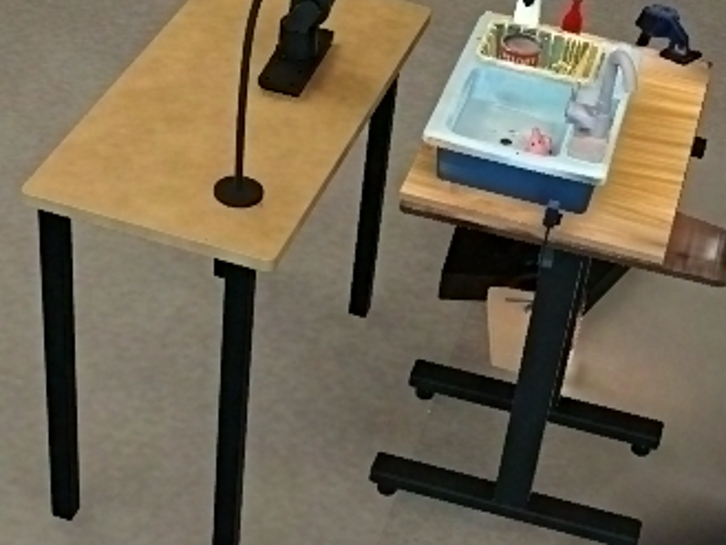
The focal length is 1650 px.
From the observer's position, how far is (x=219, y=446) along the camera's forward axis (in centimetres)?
257.1

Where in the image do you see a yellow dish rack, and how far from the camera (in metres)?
[592, 58], 2.638 metres

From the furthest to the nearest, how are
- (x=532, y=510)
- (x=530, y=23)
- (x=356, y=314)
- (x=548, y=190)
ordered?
(x=356, y=314) → (x=532, y=510) → (x=530, y=23) → (x=548, y=190)

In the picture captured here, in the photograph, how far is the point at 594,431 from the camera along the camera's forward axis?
3.019 meters

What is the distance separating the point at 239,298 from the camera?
2385 millimetres

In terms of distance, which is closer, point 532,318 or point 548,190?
point 548,190

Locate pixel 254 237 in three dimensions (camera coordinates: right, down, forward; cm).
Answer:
(-15.1, -4.9, 233.9)

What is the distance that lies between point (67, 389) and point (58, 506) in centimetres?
26.8

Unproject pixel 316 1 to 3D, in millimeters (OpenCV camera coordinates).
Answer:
(-70, -418, 2602)

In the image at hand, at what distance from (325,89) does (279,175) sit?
259 mm

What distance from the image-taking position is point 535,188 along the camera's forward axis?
94.53 inches

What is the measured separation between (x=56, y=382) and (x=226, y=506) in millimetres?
329

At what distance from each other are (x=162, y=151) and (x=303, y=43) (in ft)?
1.053

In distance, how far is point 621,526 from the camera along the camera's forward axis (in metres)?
2.803

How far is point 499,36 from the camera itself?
266.7 centimetres

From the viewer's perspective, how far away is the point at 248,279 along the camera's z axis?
2361 millimetres

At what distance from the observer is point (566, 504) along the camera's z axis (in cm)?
283.4
